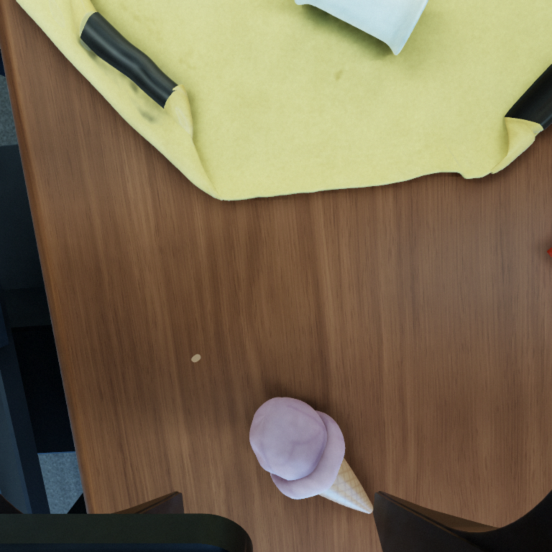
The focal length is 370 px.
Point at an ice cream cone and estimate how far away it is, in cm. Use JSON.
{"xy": [305, 436], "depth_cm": 16.4}
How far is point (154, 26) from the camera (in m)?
0.170
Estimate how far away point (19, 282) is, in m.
0.781
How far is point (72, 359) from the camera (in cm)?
20.3
